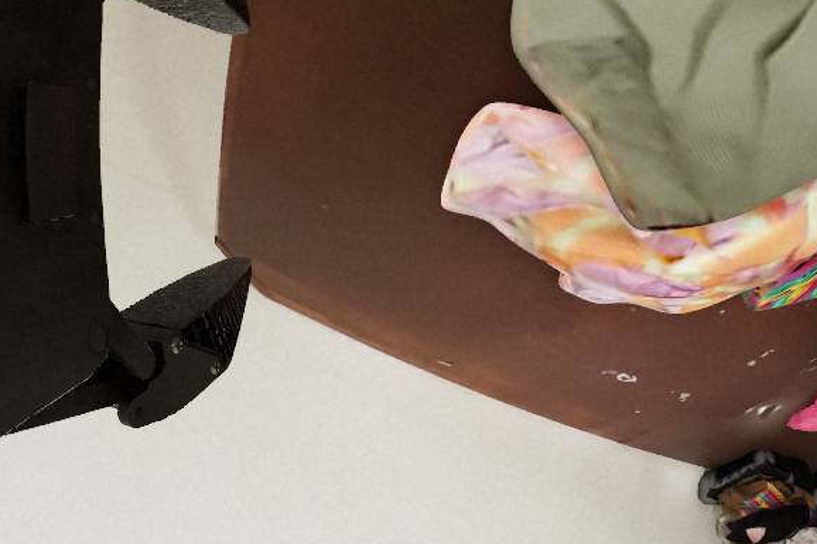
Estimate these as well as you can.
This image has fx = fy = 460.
- To center the gripper on the surface at (491, 82), go left or right?
- Right.
- What planar move lines the claw up with the surface at (715, 28), no forward motion? (Unit: millimeters)
- 238 mm to the right, then 72 mm up.
- Tell me the gap between the fingertips and the surface at (383, 205). (Unit: millimeters)
- ~276 mm.
- How much approach distance remains between the fingertips and the surface at (491, 82)? (Unit: millimeters)
- ~180 mm.
